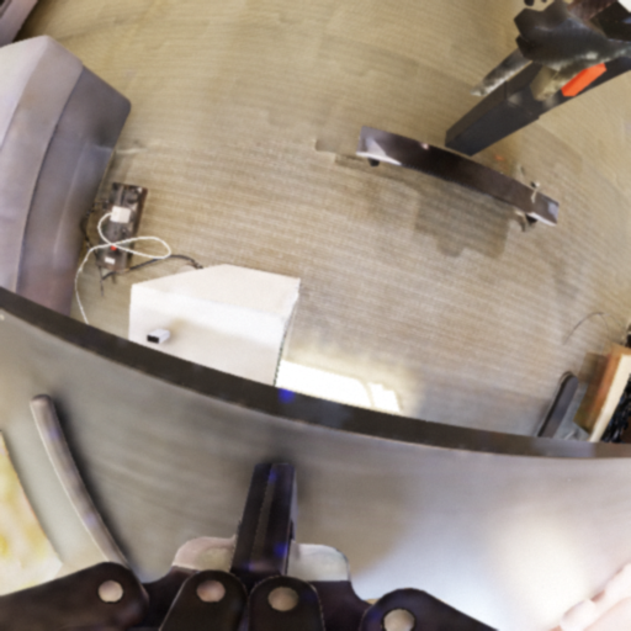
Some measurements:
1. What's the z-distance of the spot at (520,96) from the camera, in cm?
34 cm.
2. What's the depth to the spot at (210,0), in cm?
60 cm.
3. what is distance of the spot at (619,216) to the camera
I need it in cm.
74 cm.
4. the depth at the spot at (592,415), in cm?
80 cm.
